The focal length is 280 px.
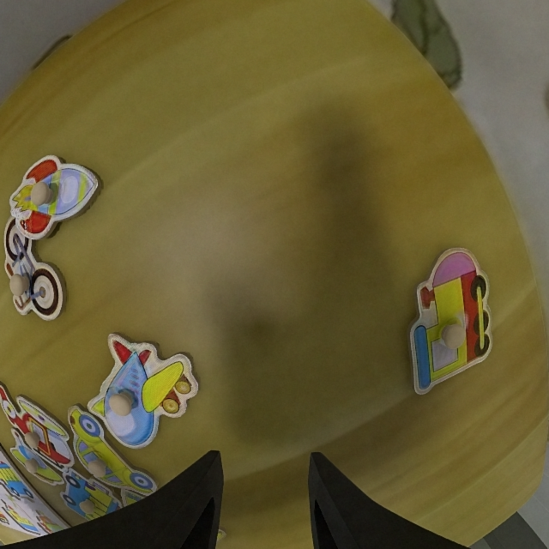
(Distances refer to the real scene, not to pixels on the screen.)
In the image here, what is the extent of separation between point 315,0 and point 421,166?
0.376 feet

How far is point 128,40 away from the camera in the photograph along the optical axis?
9.9cm

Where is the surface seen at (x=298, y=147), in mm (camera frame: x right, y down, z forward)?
(10, -54, 108)

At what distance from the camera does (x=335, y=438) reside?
0.396 feet

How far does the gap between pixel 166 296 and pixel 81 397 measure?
86 millimetres

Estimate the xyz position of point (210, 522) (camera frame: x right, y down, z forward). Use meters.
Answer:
(-0.017, 0.065, 0.050)

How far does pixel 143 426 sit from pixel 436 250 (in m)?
0.168

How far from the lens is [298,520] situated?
0.127 meters

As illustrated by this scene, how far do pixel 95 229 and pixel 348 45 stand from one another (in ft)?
0.509

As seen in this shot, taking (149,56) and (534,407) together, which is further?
(534,407)

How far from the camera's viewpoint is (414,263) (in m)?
0.113

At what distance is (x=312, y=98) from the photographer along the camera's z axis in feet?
0.347

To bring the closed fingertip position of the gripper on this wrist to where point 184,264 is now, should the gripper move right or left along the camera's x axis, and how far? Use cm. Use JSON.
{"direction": "left", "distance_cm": 3.5}

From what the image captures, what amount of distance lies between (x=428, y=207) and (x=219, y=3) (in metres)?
0.159

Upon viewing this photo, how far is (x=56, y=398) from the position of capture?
11.7cm

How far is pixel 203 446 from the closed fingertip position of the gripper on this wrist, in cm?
6.8

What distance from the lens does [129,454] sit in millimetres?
121

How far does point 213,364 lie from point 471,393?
145mm

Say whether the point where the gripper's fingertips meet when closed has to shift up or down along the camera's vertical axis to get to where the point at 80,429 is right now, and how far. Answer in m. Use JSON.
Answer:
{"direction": "down", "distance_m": 0.033}

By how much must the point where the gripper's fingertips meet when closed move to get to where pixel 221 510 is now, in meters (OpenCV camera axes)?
(-0.030, 0.090, 0.056)

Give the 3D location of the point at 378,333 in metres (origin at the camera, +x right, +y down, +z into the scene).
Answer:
(0.047, 0.026, 0.116)

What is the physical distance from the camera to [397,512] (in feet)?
0.425

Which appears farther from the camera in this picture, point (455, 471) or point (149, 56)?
point (455, 471)

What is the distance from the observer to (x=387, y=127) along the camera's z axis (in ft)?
0.353
